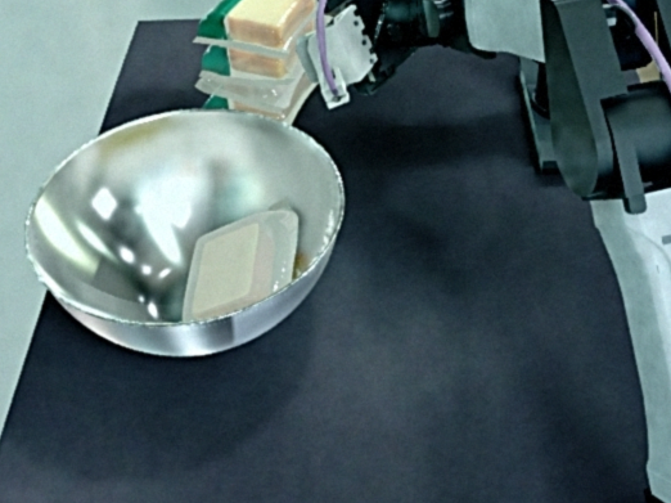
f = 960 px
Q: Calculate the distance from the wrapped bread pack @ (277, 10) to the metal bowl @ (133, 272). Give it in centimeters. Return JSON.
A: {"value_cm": 33.9}
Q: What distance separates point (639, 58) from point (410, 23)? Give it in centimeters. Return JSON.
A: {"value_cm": 30.9}
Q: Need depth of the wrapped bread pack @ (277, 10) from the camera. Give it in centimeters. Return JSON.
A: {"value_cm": 106.7}
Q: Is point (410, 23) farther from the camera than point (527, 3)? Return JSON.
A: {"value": true}
